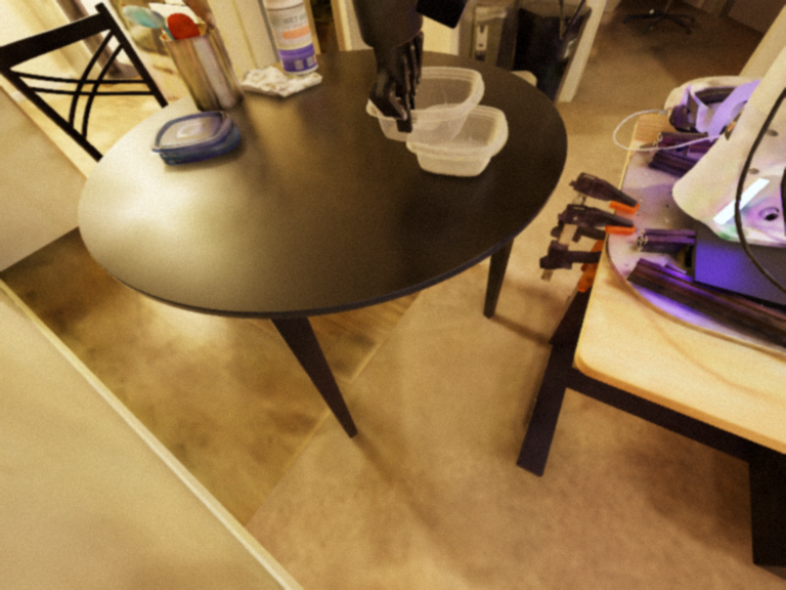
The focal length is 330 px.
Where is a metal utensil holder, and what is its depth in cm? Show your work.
Position in the image: (207, 93)
Edge pixels: (181, 77), (229, 58)
Size in the image = √((229 − 181)² + (77 − 58)²) = 52 px
Actual size ≈ 12.7 cm
Distance from the camera = focal length × actual size / size in the image = 330 × 12.7 / 52 = 80.6 cm
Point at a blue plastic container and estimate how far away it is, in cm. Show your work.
Position in the image: (194, 128)
Edge pixels: (151, 139), (231, 123)
Size in the image = √((231 − 151)² + (139 − 123)²) = 82 px
Actual size ≈ 17.6 cm
Distance from the camera = focal length × actual size / size in the image = 330 × 17.6 / 82 = 70.8 cm
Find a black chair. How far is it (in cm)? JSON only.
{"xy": [41, 42], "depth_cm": 108.7}
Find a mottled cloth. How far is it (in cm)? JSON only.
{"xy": [275, 87], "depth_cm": 90.0}
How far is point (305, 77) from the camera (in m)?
0.947
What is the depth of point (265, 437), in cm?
110.1
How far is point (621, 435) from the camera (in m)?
1.016
